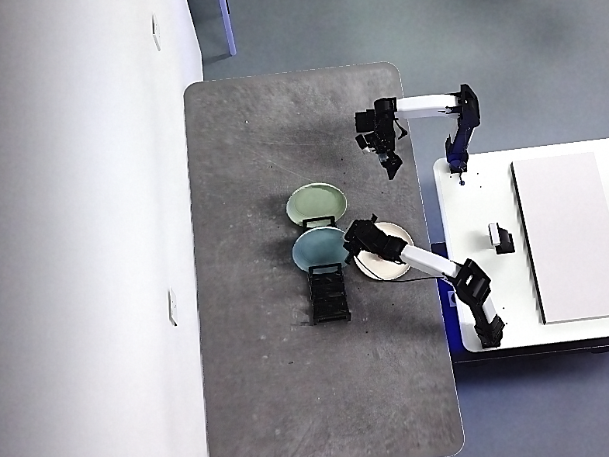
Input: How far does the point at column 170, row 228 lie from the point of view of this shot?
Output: 7.7 ft
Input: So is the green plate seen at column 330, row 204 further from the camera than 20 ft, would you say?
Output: no
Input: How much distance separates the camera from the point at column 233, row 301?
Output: 8.9 ft
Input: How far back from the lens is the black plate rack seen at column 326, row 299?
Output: 8.9 ft
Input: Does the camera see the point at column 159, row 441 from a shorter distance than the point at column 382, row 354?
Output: yes
